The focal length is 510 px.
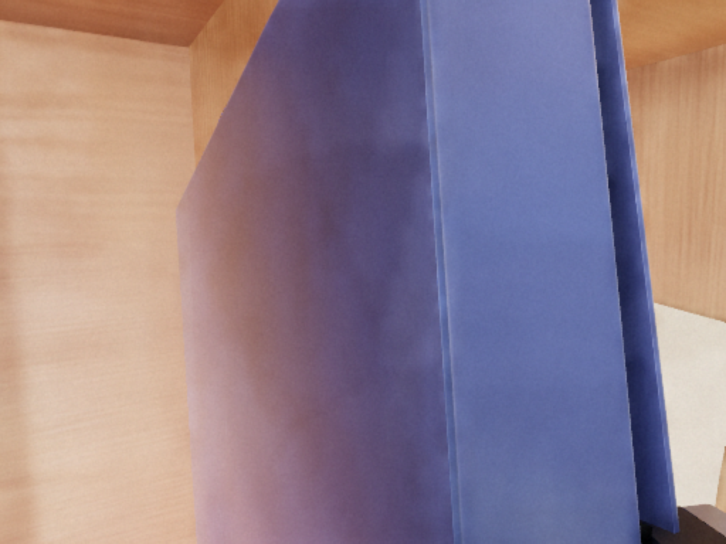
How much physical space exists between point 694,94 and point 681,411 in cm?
30.4

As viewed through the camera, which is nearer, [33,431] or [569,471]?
[569,471]

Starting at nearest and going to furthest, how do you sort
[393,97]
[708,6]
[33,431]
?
[393,97] < [708,6] < [33,431]

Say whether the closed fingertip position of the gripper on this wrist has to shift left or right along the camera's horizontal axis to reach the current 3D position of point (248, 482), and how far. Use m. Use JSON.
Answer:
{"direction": "left", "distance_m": 0.041}

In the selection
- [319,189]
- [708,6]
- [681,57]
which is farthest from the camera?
[681,57]

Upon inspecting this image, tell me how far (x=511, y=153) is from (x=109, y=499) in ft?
1.542

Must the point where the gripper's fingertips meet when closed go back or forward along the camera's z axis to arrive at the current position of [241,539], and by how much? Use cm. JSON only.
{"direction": "forward", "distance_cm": 10.3}

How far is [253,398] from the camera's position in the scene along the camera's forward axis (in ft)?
0.494

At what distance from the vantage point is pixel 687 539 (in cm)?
7.2

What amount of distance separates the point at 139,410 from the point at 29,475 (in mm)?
88

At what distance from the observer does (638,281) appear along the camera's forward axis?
7.5 cm

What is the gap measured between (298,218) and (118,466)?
1.349 ft

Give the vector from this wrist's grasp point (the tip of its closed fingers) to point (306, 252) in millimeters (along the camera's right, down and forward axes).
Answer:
(-15, -54, 13)

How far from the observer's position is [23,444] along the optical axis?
0.386m

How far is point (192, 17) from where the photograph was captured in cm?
36.3

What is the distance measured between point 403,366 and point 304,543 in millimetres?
67

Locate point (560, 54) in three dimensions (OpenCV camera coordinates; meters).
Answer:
(0.027, -0.030, 0.070)

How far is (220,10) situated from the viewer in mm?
343

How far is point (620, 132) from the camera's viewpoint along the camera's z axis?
0.075m

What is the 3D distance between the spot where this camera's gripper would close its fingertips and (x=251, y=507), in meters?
0.090

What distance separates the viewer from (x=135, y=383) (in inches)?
16.69

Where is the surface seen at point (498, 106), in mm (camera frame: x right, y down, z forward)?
(17, -21, 64)

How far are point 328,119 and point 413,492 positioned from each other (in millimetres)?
59

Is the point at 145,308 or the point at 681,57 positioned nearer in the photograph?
the point at 145,308

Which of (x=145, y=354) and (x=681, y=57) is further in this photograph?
(x=681, y=57)

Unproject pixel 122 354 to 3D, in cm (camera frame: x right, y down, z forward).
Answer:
(-19.8, 6.8, 41.7)

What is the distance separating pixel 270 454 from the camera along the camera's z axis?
13.5cm
